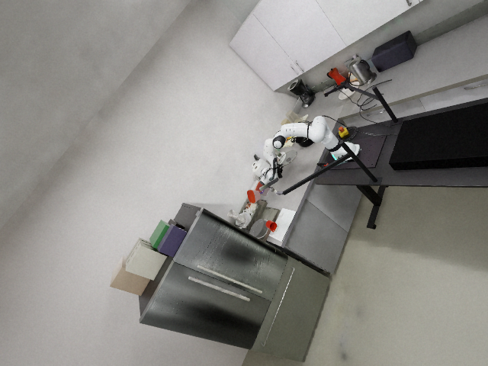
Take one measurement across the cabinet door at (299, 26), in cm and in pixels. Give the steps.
Actual span ≈ 50.0 cm
Edges: (279, 44), (321, 9)
Apparent span = √((321 - 279)² + (44 - 9)²) = 55 px
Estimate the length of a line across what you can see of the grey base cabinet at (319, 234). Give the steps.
Actual span ≈ 49.6 cm
Edges: (305, 258), (330, 218)
Apparent span = √((330 - 305)² + (258 - 218)²) = 47 px
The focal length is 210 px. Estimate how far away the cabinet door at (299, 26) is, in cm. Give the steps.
Depth = focal length · actual span / apparent span = 210 · 50.0 / 55 = 190.9 cm
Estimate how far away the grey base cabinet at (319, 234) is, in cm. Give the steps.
Depth = focal length · actual span / apparent span = 210 · 49.6 / 47 = 221.6 cm
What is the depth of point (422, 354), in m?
1.480
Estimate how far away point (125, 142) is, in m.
1.897
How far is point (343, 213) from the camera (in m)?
2.280
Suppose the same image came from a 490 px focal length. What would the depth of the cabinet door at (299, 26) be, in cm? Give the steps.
Depth = focal length · actual span / apparent span = 490 · 50.0 / 55 = 445.5 cm
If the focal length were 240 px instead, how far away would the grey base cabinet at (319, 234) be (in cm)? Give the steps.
Depth = focal length · actual span / apparent span = 240 · 49.6 / 47 = 253.3 cm
